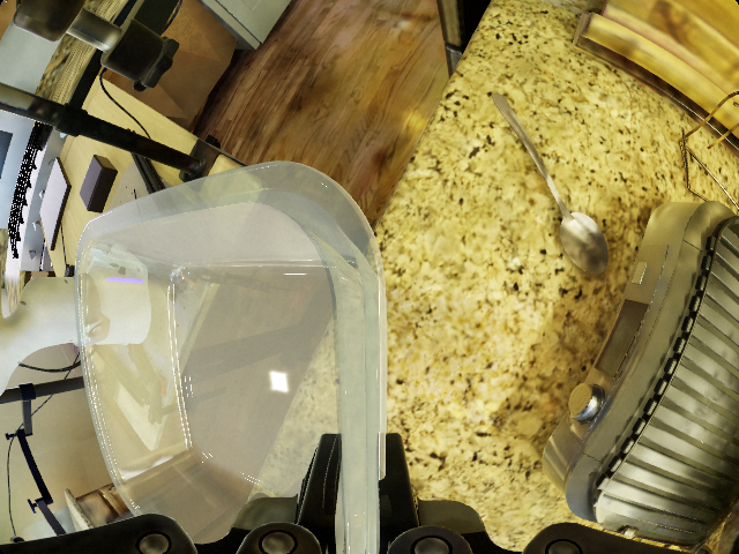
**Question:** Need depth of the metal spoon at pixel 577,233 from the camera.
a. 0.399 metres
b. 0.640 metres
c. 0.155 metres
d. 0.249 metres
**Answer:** d.

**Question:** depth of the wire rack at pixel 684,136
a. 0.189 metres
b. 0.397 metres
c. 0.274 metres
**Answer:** a.

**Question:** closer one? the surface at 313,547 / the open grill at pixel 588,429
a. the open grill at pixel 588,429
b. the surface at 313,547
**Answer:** b.

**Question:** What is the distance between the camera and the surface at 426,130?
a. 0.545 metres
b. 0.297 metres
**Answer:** b.

